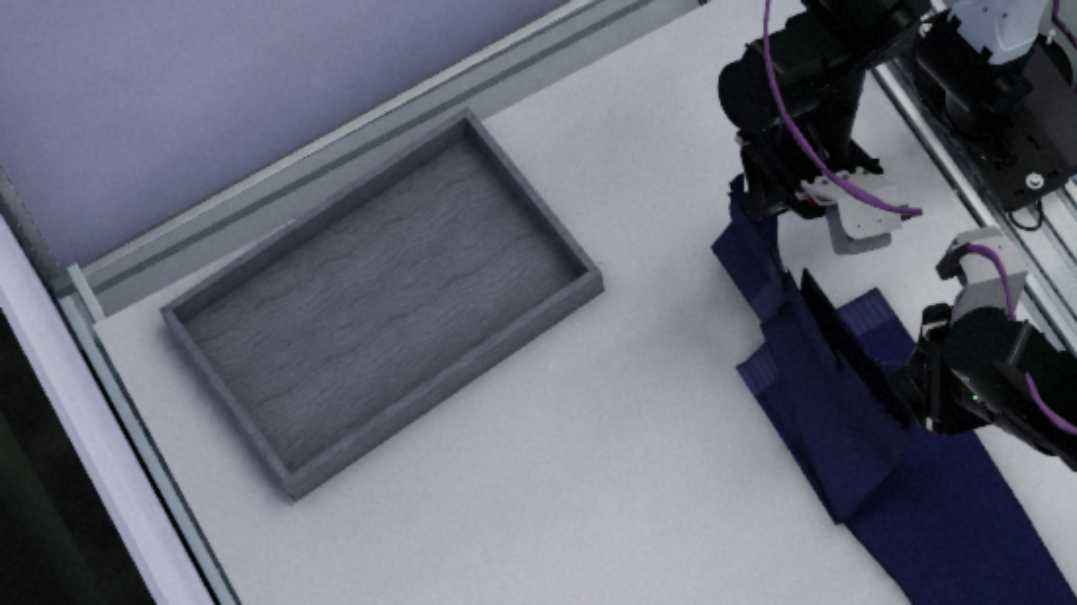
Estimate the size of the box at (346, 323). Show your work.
Real span ≈ 32.5 cm
Opposite edges: (225, 407), (538, 192)
Span in pixels = √((538 - 225)² + (407 - 192)²) = 380 px
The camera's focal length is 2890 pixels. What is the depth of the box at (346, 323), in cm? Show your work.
Depth = focal length · real span / span in pixels = 2890 · 32.5 / 380 = 247.2 cm
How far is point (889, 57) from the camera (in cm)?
221.1
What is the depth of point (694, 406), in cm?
246.5
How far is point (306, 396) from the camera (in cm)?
247.2
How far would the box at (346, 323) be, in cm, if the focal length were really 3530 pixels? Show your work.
Depth = focal length · real span / span in pixels = 3530 · 32.5 / 380 = 301.9 cm
